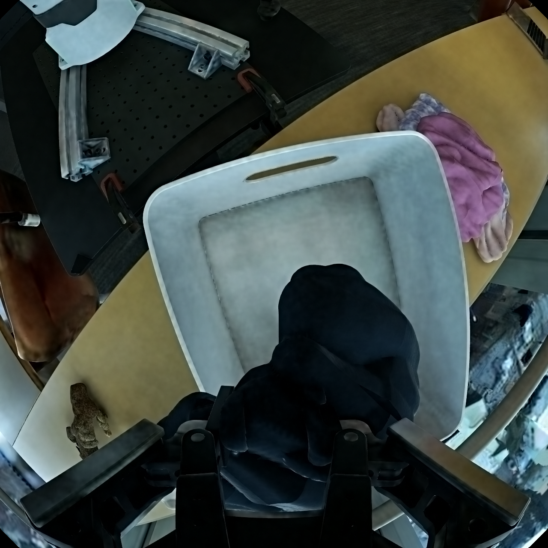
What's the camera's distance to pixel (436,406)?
11.8 in
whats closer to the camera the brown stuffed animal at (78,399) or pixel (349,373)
pixel (349,373)
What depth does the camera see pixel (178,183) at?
7.8 in
